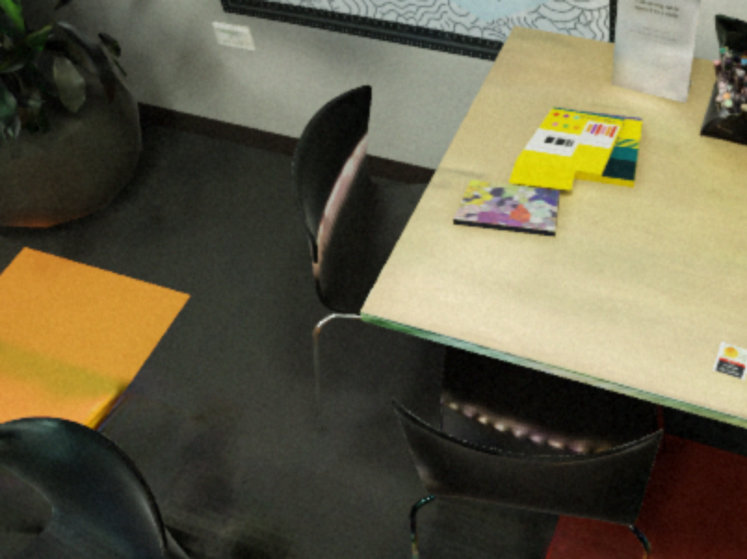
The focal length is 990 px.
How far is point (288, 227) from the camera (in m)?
3.063
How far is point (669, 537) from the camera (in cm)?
231.4
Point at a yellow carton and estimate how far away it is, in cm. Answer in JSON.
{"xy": [558, 155], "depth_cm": 210.7}
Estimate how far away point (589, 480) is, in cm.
170.5
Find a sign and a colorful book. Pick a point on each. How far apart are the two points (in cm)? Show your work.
Sign: pixel (655, 54), depth ~ 217.7 cm
Colorful book: pixel (532, 218), depth ~ 200.3 cm
Difference across the image ~ 45.2 cm
Depth difference = 217.7 - 200.3 = 17.4 cm
Distance = sqrt(difference across the image**2 + depth difference**2) = sqrt(45.2**2 + 17.4**2) = 48.4 cm
